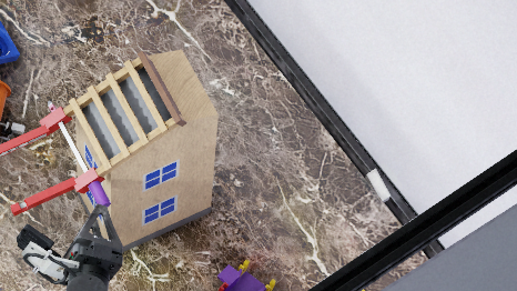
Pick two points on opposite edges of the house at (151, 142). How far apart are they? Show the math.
Real size ≈ 19.8 cm
Opposite edges: (96, 167), (217, 114)
Size in pixels = √((217 - 96)² + (167 - 114)²) = 132 px
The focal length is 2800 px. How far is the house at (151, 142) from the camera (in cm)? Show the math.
Distance = focal length · real size / size in pixels = 2800 · 19.8 / 132 = 420.0 cm
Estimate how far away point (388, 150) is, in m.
4.36
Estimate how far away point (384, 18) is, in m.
4.05
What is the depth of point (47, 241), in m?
3.92
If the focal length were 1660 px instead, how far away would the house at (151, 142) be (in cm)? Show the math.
Distance = focal length · real size / size in pixels = 1660 · 19.8 / 132 = 249.0 cm
